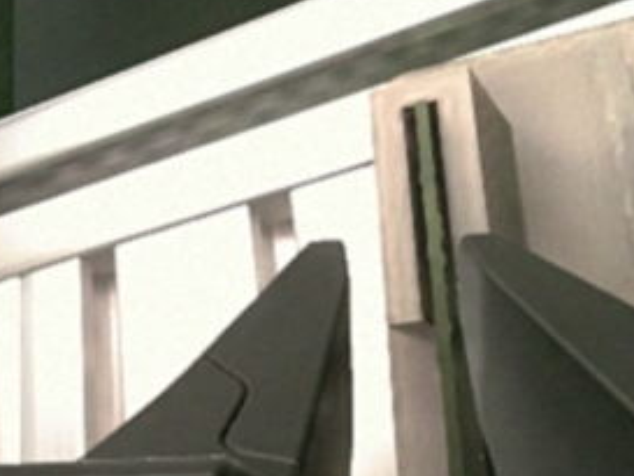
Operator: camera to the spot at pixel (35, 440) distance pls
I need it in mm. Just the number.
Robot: 187
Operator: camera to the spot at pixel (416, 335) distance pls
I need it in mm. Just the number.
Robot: 134
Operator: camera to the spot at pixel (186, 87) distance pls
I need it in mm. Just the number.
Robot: 194
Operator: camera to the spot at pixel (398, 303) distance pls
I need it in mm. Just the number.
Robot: 127
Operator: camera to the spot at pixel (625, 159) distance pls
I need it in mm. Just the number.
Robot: 143
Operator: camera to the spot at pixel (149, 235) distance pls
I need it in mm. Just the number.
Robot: 188
